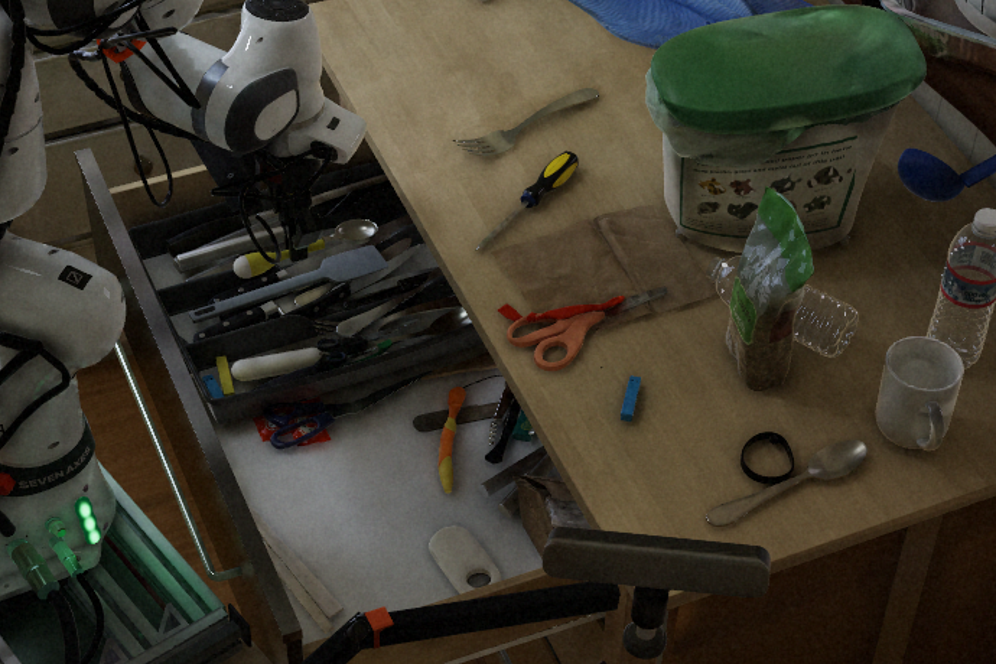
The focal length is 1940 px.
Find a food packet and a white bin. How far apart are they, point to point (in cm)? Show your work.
Food packet: at (784, 253), depth ~ 197.2 cm
White bin: at (772, 95), depth ~ 208.0 cm
Gap in the image plane ~ 18.0 cm
Depth gap = 208.0 - 197.2 = 10.8 cm
Distance = sqrt(gap in the image plane**2 + depth gap**2) = sqrt(18.0**2 + 10.8**2) = 21.0 cm
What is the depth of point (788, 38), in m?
2.11
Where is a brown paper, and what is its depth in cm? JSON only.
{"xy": [568, 273], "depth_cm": 220.1}
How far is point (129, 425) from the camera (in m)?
3.27
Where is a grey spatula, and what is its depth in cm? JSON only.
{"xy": [365, 256], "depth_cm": 246.2}
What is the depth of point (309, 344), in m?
2.39
